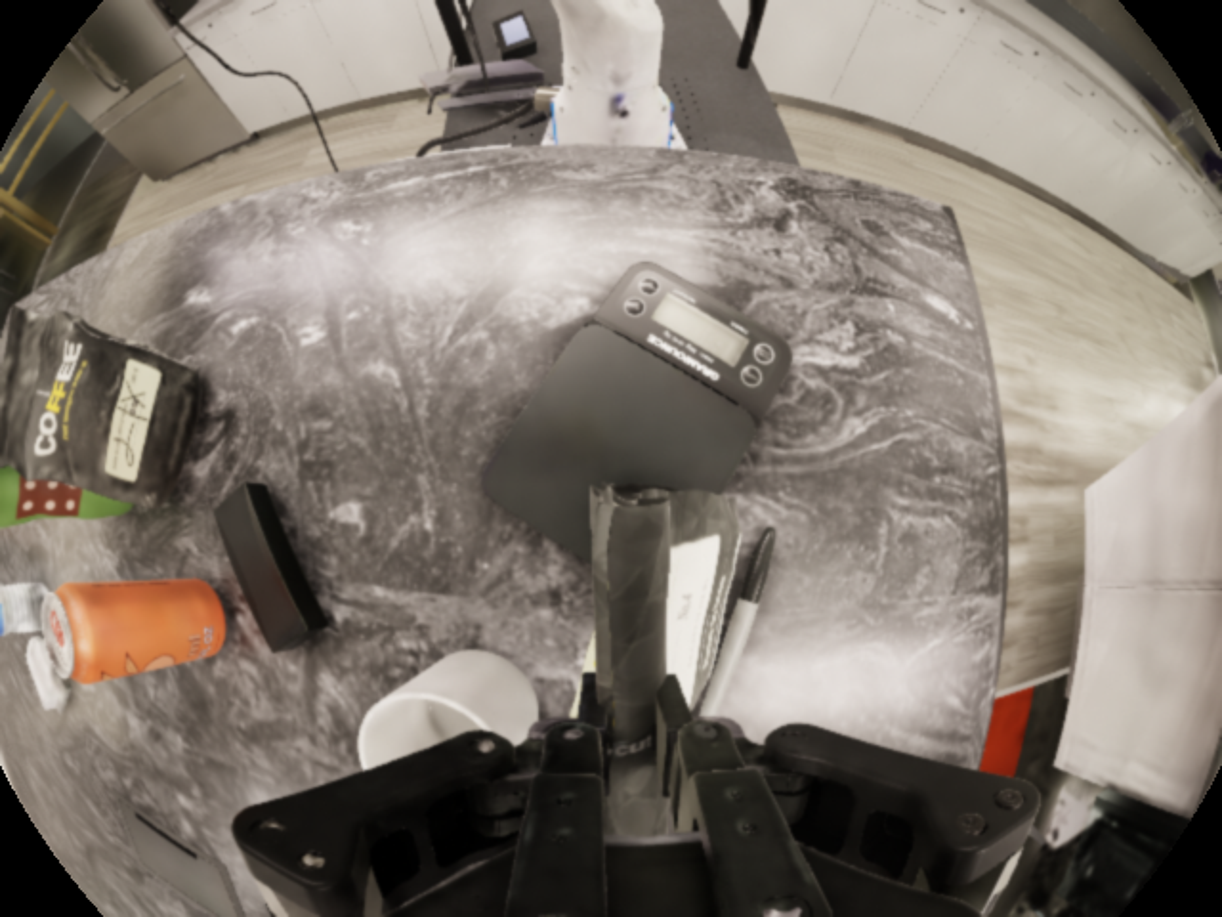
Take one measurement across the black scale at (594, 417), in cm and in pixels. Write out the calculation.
Actual size ≈ 12.8 cm
Edges: (553, 363), (730, 481)
Apparent size = √((730 − 553)² + (481 − 363)²) = 213 px
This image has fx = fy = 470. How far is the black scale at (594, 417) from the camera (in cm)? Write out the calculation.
Distance from the camera = focal length × actual size / apparent size = 470 × 12.8 / 213 = 28.2 cm
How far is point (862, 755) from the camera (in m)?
0.069
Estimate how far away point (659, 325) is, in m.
0.301
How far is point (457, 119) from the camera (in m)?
0.620
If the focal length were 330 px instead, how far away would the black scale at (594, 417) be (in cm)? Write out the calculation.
Distance from the camera = focal length × actual size / apparent size = 330 × 12.8 / 213 = 19.8 cm
